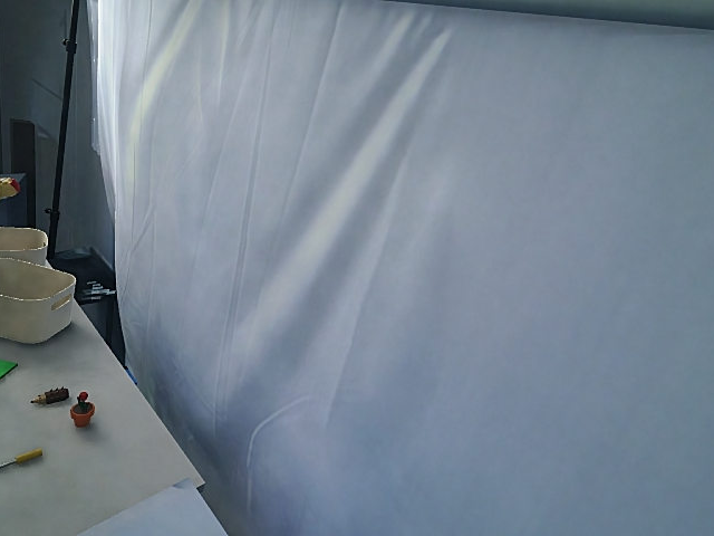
> What's the distance between the tulip pot located at (77, 412) and point (18, 360)? Use cm. Digits only.
30.3
> How far back from the lens is point (51, 257)? Use cm. Digits only.
182.7
> Check whether the distance from the camera to the rod located at (25, 458) is below 200 cm.
yes
> Less than 80 cm between the lens and point (41, 340)?
no
> Is the tulip pot located at (77, 412) less than 71 cm away from where the picture was taken?
no
> Compared with point (71, 50), is point (47, 342) farther from the camera?
no
